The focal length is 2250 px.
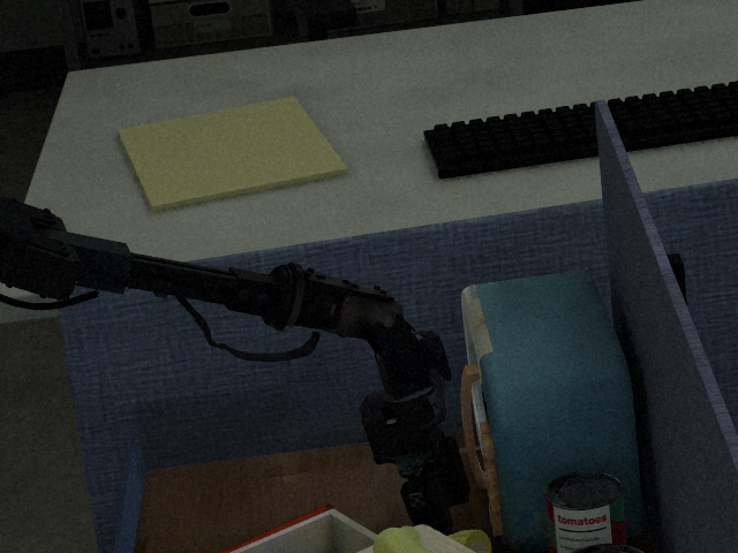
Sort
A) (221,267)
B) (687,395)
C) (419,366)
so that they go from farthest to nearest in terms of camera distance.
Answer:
(221,267), (419,366), (687,395)

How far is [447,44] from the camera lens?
276.4 centimetres

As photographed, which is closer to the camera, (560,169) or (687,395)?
(687,395)

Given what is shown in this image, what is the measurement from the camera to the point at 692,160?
2.280 metres

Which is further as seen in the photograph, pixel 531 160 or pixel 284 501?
pixel 531 160

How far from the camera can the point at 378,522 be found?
5.823 feet

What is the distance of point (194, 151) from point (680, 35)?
24.41 inches

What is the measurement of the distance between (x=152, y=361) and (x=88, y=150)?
0.650 meters

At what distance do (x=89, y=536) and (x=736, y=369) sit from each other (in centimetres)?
148.2

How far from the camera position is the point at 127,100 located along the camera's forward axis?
2708 mm

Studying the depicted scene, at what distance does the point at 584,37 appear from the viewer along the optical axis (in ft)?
8.927

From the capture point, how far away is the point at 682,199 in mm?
1951

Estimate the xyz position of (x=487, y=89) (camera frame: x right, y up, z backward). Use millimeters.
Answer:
(136, 215, -2579)

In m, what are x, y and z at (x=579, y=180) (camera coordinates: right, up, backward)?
(0.212, 0.097, -2.267)

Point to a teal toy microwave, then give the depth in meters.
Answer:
[539,363], 1.660 meters

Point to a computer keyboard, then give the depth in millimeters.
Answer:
(522,144), 2327 millimeters

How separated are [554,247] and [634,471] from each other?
0.328 meters

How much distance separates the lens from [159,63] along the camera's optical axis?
2837 millimetres

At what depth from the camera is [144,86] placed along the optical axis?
2.752 m
